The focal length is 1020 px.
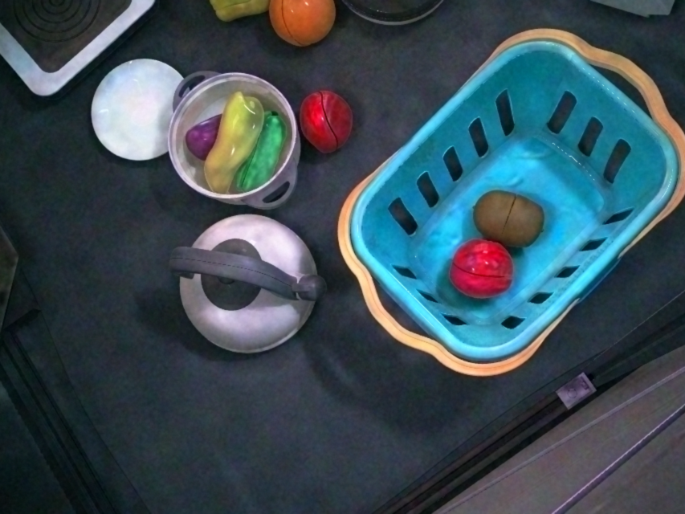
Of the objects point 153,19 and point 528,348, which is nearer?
point 528,348

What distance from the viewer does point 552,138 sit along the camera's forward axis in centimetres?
92.6

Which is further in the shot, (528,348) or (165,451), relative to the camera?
(165,451)

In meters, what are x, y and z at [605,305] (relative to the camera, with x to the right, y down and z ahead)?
(0.234, 0.043, 0.897)

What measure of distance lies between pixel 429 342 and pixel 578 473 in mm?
506

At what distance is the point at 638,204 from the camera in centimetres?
82.2

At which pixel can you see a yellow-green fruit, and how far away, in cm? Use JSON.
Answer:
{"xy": [248, 121], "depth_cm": 90.6}

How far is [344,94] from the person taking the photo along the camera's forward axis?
966 millimetres

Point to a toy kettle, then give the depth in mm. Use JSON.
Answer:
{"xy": [229, 331], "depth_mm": 885}

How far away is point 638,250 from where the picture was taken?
0.902m

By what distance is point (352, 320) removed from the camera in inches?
36.49

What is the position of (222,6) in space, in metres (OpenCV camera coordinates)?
(-0.114, -0.238, 0.968)

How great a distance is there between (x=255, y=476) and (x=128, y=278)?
0.727 feet

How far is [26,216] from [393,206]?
35.6cm

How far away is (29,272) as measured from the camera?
97.9 centimetres

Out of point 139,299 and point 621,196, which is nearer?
point 621,196

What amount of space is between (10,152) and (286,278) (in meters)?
0.338

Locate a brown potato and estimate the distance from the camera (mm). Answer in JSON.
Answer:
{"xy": [511, 223], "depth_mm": 876}

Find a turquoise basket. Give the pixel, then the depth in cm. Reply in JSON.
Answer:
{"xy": [519, 61], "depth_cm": 82.6}

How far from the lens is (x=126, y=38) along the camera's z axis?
993 mm

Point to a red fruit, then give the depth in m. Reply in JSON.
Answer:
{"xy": [490, 259], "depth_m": 0.866}

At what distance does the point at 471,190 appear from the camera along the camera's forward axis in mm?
930
